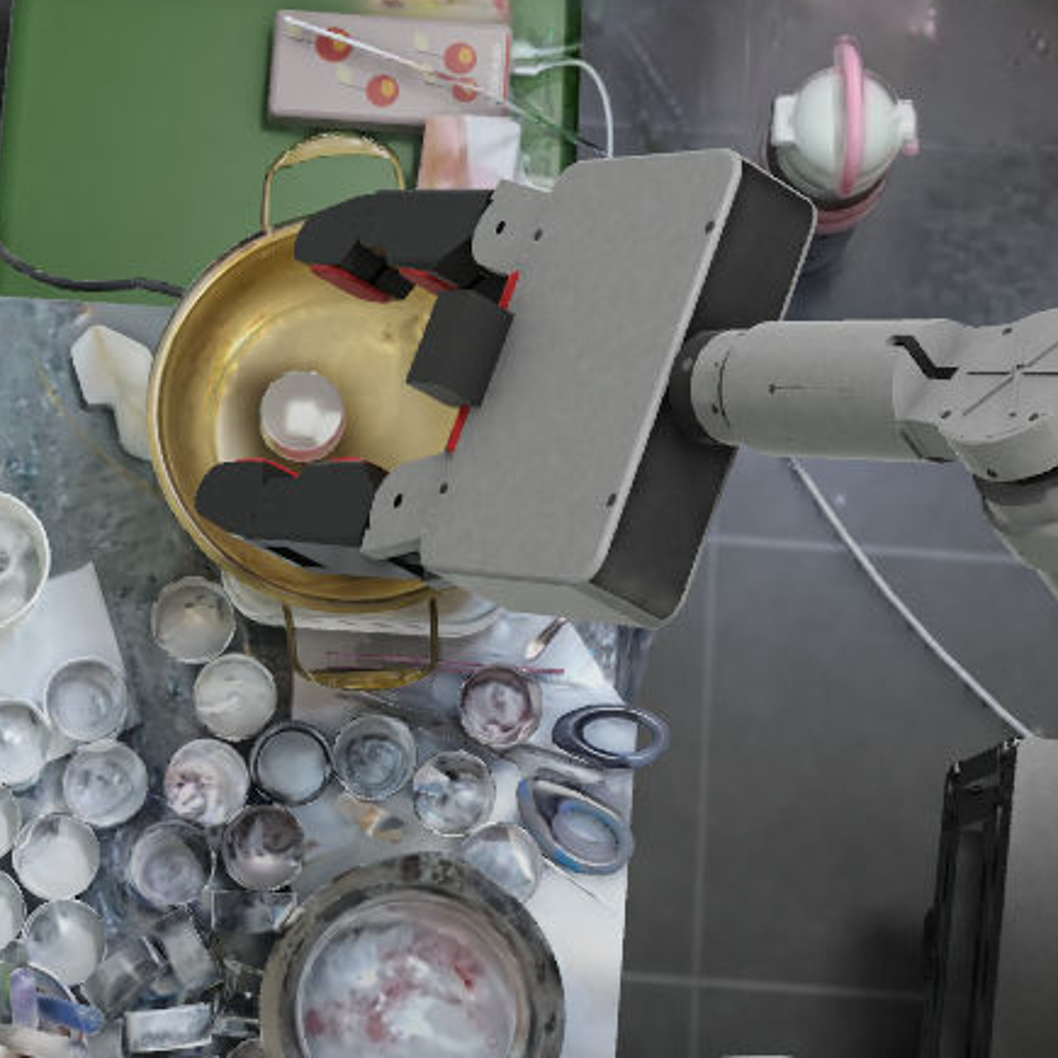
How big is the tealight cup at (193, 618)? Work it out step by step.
True span: about 4.2 cm
Edges: (163, 588), (223, 649)
Span in the image = sqrt((223 - 163)^2 + (649 - 588)^2) = 86 px
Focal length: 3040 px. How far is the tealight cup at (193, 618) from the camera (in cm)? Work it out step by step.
Distance = focal length * true span / span in the image = 3040 * 4.2 / 86 = 148.5 cm
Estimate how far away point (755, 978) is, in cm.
198.8
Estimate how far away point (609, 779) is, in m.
1.50
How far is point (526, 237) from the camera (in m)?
1.22
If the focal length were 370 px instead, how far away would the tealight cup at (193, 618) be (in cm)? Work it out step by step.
Distance = focal length * true span / span in the image = 370 * 4.2 / 86 = 18.1 cm
